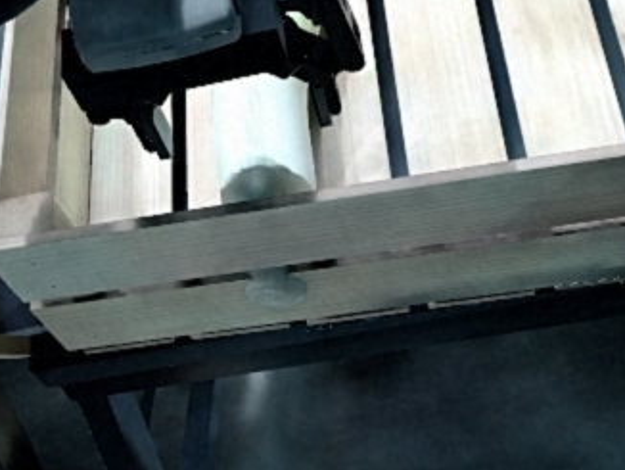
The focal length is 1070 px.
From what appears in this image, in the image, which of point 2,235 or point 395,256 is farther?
point 395,256

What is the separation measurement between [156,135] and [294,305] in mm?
135

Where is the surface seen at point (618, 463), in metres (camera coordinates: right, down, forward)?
(0.279, 0.208, 1.015)

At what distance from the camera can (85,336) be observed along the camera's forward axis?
2.140 ft

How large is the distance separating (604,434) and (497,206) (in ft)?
1.853

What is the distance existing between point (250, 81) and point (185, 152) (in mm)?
133

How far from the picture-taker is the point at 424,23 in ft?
2.464

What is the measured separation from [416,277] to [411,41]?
206 millimetres

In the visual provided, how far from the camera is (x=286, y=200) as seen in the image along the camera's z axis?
0.537 metres

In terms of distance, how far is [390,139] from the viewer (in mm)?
740

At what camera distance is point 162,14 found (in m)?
0.399

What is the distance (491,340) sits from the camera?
1.181 metres

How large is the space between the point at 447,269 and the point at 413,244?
0.127 feet

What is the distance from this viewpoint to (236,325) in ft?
2.144

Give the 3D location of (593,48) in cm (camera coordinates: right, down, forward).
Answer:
(18.6, -12.4, 71.8)

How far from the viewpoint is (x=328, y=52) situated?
548 mm

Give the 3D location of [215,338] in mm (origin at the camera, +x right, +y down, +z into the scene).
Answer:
(-61, 65, 677)

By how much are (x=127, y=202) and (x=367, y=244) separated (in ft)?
0.698

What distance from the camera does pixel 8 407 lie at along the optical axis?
777mm
